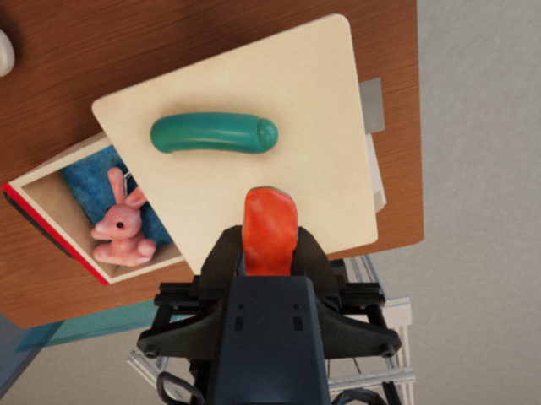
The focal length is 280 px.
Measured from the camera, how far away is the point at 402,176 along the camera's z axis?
29.3 cm

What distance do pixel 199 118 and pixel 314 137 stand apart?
0.068 m

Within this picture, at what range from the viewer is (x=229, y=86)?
0.499 ft

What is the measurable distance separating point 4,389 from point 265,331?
0.695m

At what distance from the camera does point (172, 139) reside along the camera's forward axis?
0.145 meters

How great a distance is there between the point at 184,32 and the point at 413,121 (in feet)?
0.719

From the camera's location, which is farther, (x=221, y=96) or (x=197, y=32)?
(x=197, y=32)

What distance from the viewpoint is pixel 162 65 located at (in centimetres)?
23.8

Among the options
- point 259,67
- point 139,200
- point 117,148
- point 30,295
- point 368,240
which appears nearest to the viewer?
point 259,67

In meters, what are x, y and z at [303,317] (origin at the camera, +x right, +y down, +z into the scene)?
(0.009, 0.033, 0.078)

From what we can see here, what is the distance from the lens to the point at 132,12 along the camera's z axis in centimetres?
21.8

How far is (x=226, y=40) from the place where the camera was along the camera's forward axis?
228 mm

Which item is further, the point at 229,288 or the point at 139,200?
the point at 139,200

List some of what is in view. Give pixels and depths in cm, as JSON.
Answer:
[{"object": "green cucumber toy", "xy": [237, 134], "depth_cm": 14.3}, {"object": "pink plush toy", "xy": [122, 224], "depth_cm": 22.1}]

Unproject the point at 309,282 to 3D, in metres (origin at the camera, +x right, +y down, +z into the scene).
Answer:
(0.013, 0.026, 0.090)

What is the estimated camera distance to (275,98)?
0.155 meters

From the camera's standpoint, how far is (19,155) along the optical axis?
281 millimetres

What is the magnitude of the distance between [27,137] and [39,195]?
10.0 centimetres
